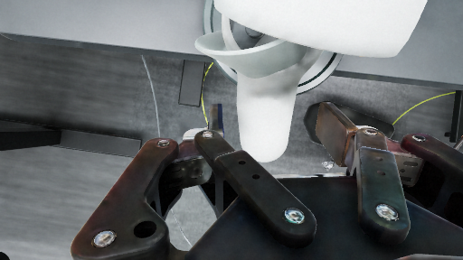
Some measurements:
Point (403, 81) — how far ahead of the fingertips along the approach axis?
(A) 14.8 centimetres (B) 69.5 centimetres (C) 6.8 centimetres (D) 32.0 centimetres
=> C
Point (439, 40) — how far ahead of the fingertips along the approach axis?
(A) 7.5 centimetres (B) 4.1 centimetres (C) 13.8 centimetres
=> A
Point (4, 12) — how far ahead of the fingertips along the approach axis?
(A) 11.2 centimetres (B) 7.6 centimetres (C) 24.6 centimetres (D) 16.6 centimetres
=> B
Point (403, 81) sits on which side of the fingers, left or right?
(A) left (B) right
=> B
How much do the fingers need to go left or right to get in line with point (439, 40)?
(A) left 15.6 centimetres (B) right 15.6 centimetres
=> B
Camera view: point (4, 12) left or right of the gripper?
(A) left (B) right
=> A
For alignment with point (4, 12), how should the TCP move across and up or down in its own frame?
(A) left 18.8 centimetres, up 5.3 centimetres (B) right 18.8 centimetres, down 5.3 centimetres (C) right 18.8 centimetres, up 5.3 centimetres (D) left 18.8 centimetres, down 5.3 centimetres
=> A
